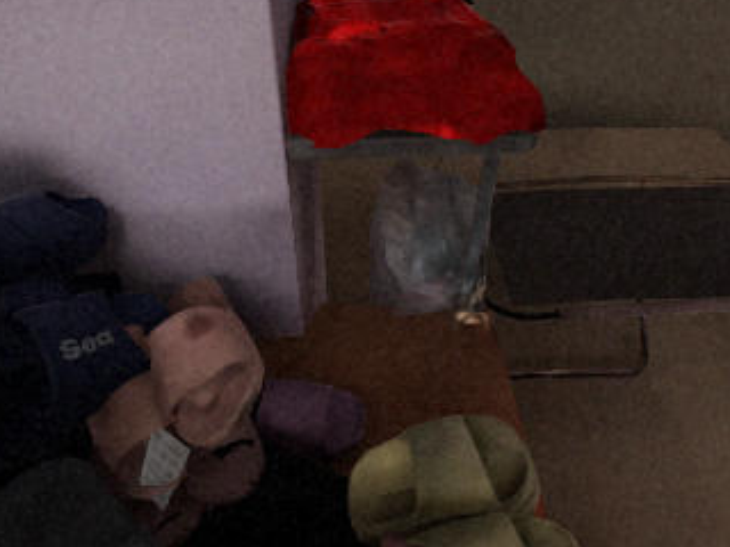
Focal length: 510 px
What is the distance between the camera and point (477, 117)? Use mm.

595mm.

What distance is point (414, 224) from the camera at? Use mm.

About 839mm from the camera.

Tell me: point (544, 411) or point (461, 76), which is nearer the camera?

Point (461, 76), it seems.

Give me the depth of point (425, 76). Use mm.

Roughly 562mm from the viewpoint.

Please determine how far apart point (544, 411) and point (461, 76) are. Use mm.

1303mm

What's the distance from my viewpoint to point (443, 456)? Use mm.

Roughly 464mm.

